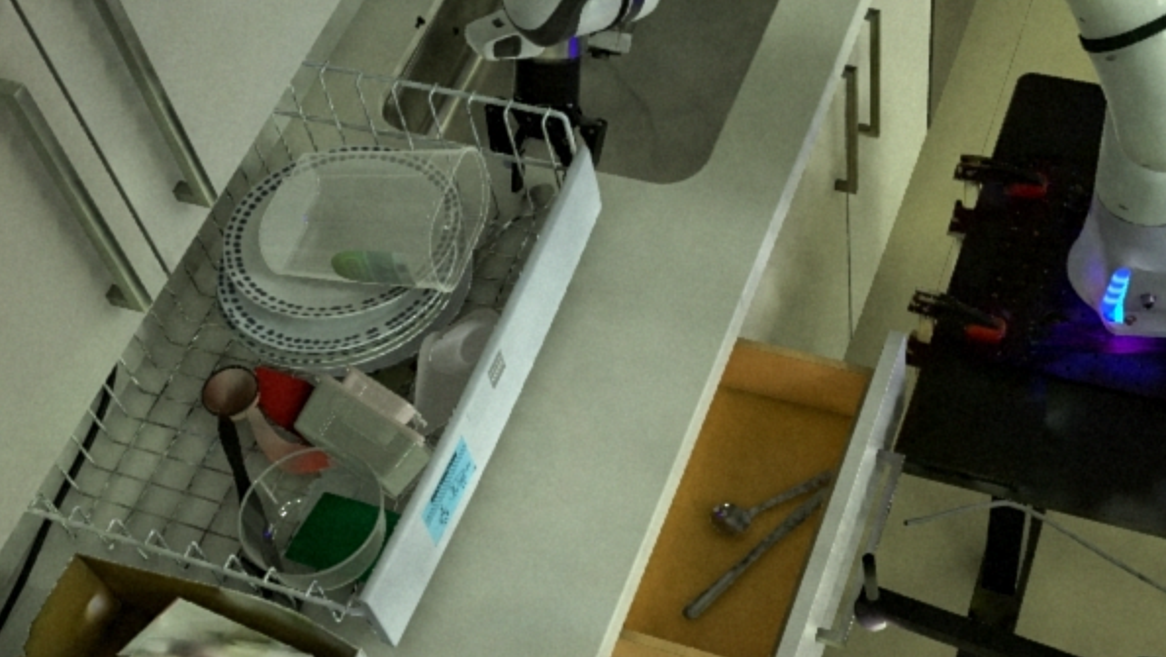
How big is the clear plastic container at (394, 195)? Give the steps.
Actual size ≈ 22.5 cm
Edge pixels: (270, 200), (483, 222)
Size in the image = sqrt((483 - 270)^2 + (222 - 200)^2) = 214 px
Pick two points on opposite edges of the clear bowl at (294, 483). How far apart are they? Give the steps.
Actual size ≈ 14.9 cm
Edge pixels: (237, 518), (386, 518)
Size in the image = 386 - 237 = 149 px
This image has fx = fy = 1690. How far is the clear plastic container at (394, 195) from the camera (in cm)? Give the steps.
Distance from the camera = focal length * actual size / size in the image = 1690 * 22.5 / 214 = 177.7 cm
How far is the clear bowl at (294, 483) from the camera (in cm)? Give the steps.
Distance from the camera = focal length * actual size / size in the image = 1690 * 14.9 / 149 = 169.0 cm
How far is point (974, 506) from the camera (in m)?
1.380
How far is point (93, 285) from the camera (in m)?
1.254
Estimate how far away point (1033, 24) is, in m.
3.165
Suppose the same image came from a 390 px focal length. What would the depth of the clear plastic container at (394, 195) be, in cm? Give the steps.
Distance from the camera = focal length * actual size / size in the image = 390 * 22.5 / 214 = 41.0 cm
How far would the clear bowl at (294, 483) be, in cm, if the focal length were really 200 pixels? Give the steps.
Distance from the camera = focal length * actual size / size in the image = 200 * 14.9 / 149 = 20.0 cm
